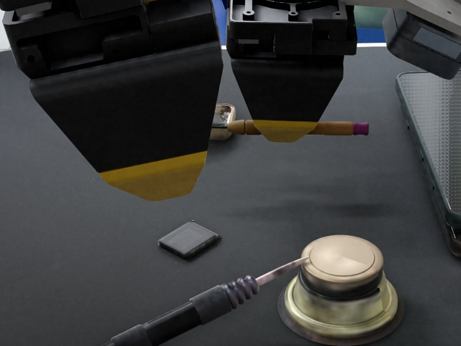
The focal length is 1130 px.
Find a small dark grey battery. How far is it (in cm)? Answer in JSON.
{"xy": [181, 238], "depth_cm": 61.2}
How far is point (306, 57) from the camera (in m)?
0.602
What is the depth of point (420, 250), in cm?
60.3
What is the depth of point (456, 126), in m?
0.681
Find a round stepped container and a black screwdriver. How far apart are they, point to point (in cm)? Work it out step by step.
Round stepped container: at (341, 296), depth ~ 53.6 cm
Black screwdriver: at (219, 304), depth ~ 52.6 cm
Difference across the image ~ 5.8 cm
Depth difference = 53.6 - 52.6 = 1.0 cm
Total distance = sqrt(difference across the image**2 + depth difference**2) = sqrt(5.8**2 + 1.0**2) = 5.9 cm
